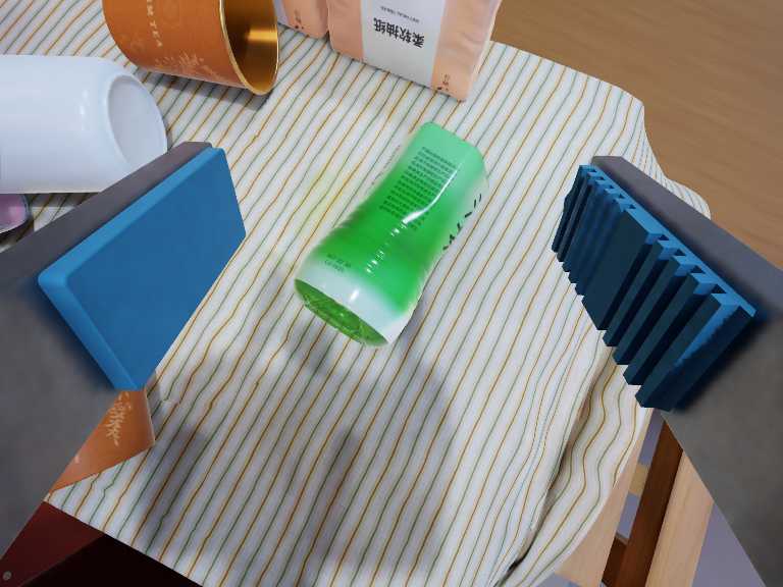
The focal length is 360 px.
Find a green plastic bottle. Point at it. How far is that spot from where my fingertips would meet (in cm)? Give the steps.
Where the fingertips would meet: at (398, 200), depth ≈ 8.3 cm
Green plastic bottle: at (386, 230), depth ≈ 18.7 cm
Forward = object depth − fingertip depth = 18.7 − 8.3 = 10.4 cm
Right of the fingertips ≈ -0.4 cm
Down from the fingertips ≈ -1.1 cm
Total distance = √(forward² + right² + down²) = √(10.4² + (-0.4)² + (-1.1)²) = 10.5 cm
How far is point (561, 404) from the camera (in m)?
0.24
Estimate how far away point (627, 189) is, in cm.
6.4
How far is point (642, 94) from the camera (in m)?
0.65
